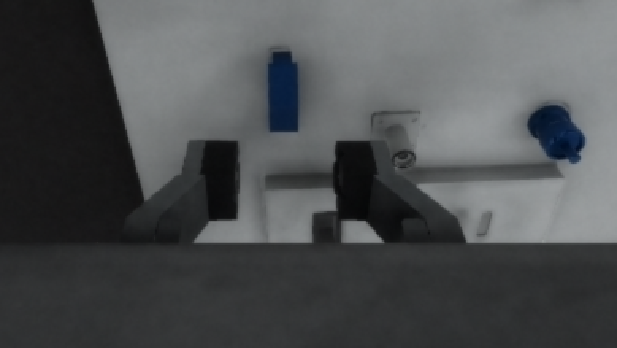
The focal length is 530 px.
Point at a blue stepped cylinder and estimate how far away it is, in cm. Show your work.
Position in the image: (548, 119)
Opposite edges: (539, 109), (578, 161)
Size in pixels = sqrt((578 - 539)**2 + (161 - 109)**2) = 65 px
Actual size ~ 2.3 cm
Depth = focal length * actual size / size in pixels = 530 * 2.3 / 65 = 18.8 cm
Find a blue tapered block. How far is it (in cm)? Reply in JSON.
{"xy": [283, 67], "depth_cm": 16.9}
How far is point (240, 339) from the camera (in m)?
0.093
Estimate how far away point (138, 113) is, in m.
0.195
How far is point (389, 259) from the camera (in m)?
0.107
